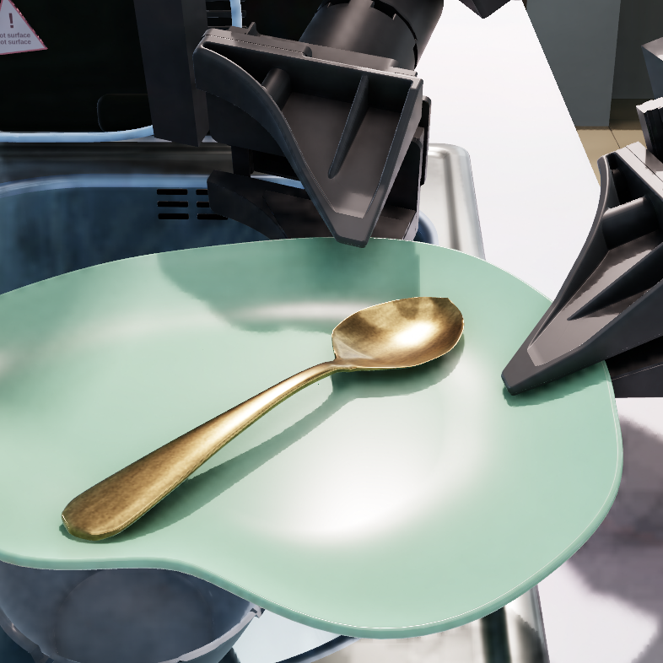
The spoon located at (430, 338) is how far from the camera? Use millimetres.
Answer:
427mm
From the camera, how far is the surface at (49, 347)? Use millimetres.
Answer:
415mm
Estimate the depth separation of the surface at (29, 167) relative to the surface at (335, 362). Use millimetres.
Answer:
436mm
